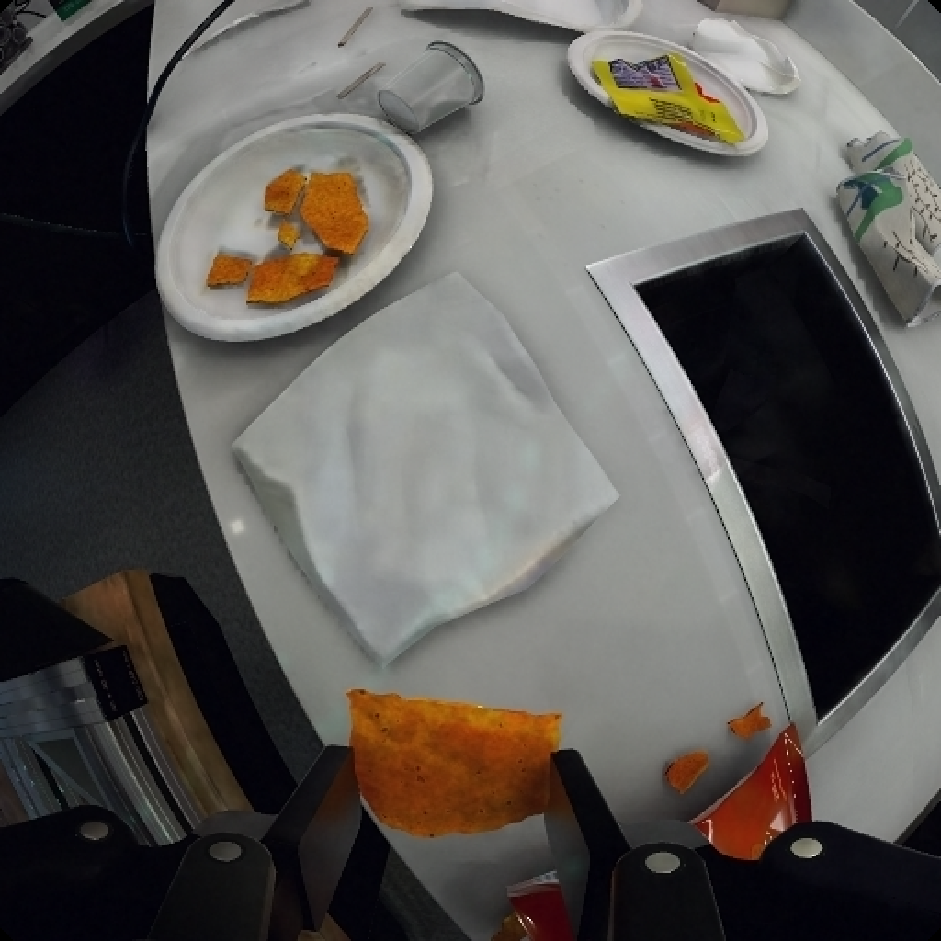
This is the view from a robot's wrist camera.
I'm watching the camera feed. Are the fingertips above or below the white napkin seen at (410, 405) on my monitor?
Below
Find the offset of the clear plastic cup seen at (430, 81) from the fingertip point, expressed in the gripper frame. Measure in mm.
Left: 17 millimetres / up: 283 millimetres / forward: 57 millimetres
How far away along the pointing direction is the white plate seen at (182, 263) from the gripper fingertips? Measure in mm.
81 millimetres
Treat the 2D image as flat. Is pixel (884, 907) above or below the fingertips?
Below
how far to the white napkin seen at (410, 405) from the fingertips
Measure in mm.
140 millimetres
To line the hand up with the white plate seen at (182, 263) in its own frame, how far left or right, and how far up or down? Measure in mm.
Left: 147 millimetres / up: 189 millimetres
